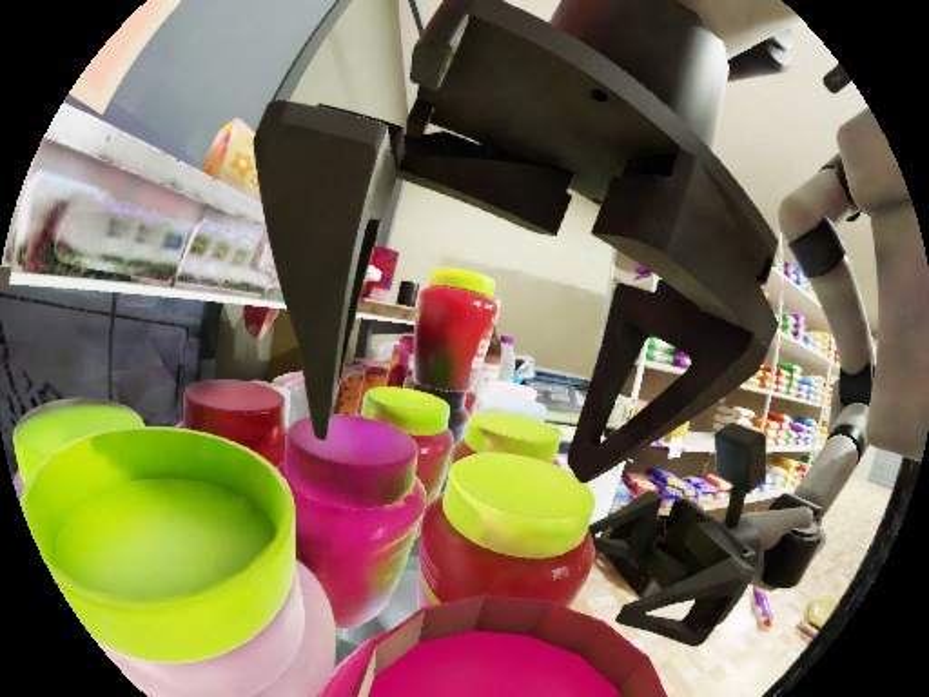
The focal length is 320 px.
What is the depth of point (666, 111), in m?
0.040
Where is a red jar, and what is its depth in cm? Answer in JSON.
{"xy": [445, 345], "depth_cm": 37.8}
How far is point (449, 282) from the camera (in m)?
0.389
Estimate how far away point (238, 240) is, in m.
0.158
